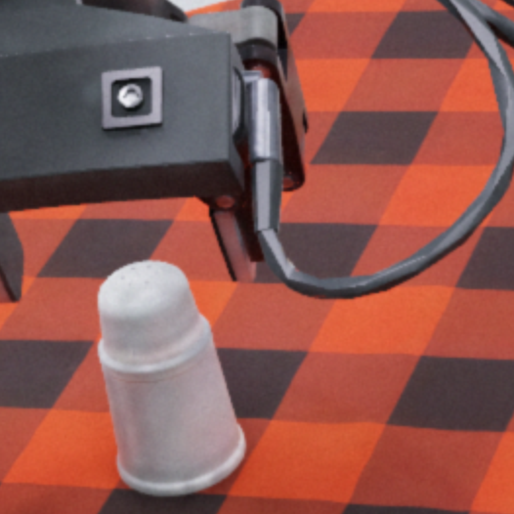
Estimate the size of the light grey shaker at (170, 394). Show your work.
True size ≈ 7.8 cm
Opposite edges: (148, 261), (188, 494)
Size in pixels = √((188 − 148)² + (494 − 261)²) = 236 px
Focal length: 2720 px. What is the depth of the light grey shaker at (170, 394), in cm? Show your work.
Distance from the camera = focal length × true size / size in pixels = 2720 × 7.8 / 236 = 89.9 cm
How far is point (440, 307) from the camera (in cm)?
94.4
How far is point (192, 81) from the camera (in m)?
0.641
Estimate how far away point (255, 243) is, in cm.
81.0
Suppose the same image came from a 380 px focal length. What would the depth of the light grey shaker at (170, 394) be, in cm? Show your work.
Distance from the camera = focal length × true size / size in pixels = 380 × 7.8 / 236 = 12.6 cm
